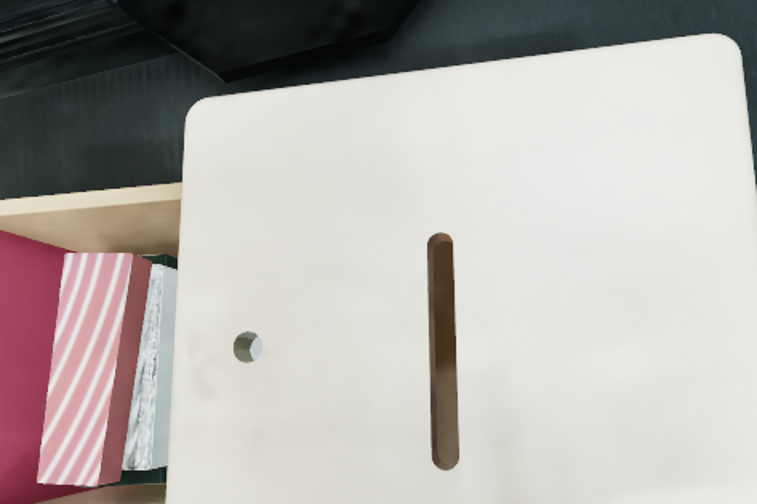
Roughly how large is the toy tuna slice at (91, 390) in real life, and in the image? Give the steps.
Physical span ≈ 7.4 cm
Edges: (80, 484), (109, 253)
Apparent span = √((109 − 80)² + (484 − 253)²) = 233 px
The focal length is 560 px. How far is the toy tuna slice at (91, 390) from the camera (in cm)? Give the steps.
Distance from the camera = focal length × physical span / apparent span = 560 × 7.4 / 233 = 17.8 cm
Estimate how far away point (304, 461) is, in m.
0.14
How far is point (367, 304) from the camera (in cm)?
14.3
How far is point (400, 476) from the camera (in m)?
0.13
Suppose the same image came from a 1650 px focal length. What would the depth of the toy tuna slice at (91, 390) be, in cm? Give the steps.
Distance from the camera = focal length × physical span / apparent span = 1650 × 7.4 / 233 = 52.4 cm
